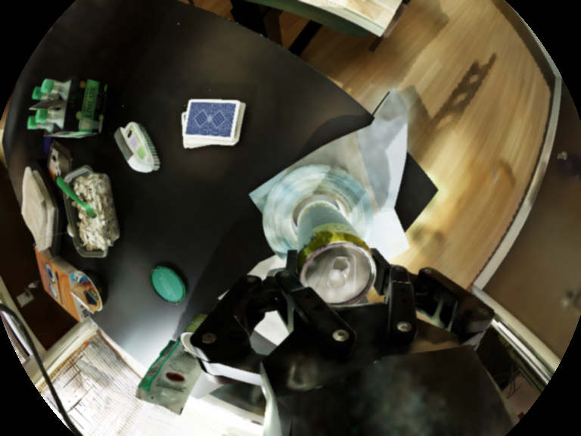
Relative to the camera, the cardboard bottle carrier at (90, 109) sits at a depth of 24.3cm.
The distance between the lens and the clear plastic box at (75, 212) is 29.6cm.
The photo places the spot at (94, 91) at a depth of 23.8cm.
Along the camera's viewing axis, the green round lid at (170, 278) is 36.6cm out.
